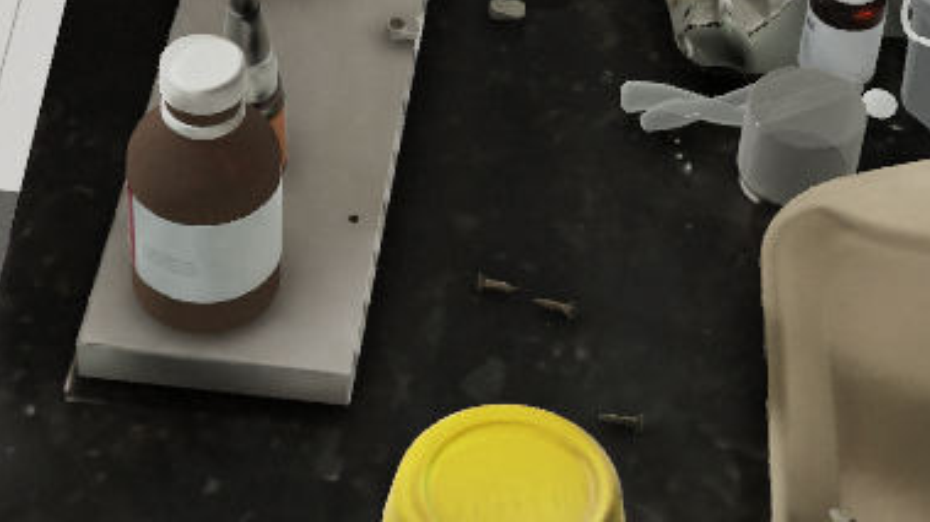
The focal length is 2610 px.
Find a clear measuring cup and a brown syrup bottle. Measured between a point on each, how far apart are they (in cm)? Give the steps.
Clear measuring cup: at (803, 104), depth: about 102.3 cm
Brown syrup bottle: at (212, 197), depth: about 89.1 cm
Offset in the image plane: about 21.7 cm
Depth offset = 102.3 - 89.1 = 13.2 cm
Total distance = sqrt(offset in the image plane^2 + depth offset^2) = sqrt(21.7^2 + 13.2^2) = 25.4 cm
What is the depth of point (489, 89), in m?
1.07
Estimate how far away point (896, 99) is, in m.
1.08
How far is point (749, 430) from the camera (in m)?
0.95
